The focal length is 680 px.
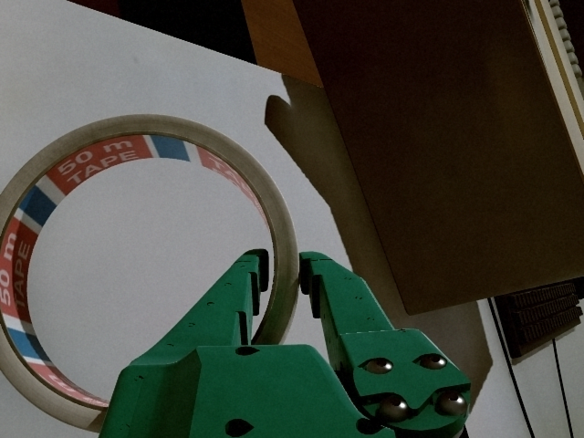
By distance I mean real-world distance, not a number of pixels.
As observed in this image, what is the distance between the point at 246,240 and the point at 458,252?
197 millimetres

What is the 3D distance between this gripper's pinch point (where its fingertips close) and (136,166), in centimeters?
14.0

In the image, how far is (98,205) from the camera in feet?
0.933

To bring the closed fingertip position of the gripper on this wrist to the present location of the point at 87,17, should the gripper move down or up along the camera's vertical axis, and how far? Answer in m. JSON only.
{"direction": "up", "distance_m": 0.104}

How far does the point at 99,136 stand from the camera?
19.9 cm

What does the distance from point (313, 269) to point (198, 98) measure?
8.36 inches

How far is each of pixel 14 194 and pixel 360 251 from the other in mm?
325

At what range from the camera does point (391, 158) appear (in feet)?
1.671

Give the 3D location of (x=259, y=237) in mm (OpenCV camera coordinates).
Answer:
(-18, 11, 383)

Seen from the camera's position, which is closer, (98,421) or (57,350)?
(98,421)

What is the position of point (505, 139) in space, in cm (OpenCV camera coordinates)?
(14.8, -5.5, 47.1)

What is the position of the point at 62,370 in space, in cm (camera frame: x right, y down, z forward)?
(-8.3, 5.5, 24.6)

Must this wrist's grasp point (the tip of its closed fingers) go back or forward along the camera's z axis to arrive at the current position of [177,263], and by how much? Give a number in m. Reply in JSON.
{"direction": "forward", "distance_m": 0.115}

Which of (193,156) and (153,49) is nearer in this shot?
(193,156)

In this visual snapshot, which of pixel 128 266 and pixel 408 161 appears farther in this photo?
pixel 408 161

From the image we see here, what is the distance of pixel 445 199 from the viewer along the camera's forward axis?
498 millimetres

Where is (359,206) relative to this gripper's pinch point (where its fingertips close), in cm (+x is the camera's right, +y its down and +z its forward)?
(4.5, -2.0, 31.2)

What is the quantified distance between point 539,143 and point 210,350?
38.9 cm

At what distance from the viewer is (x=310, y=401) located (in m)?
0.114

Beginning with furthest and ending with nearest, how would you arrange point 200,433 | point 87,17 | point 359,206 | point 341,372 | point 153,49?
point 359,206, point 153,49, point 87,17, point 341,372, point 200,433

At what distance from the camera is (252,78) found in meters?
0.429

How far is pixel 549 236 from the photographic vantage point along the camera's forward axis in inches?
18.58

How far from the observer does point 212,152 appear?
0.197m

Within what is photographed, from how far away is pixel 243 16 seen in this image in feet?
3.064

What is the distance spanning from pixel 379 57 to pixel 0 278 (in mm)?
365

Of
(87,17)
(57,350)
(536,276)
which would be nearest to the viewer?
(57,350)

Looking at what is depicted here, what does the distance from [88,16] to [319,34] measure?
0.235 metres
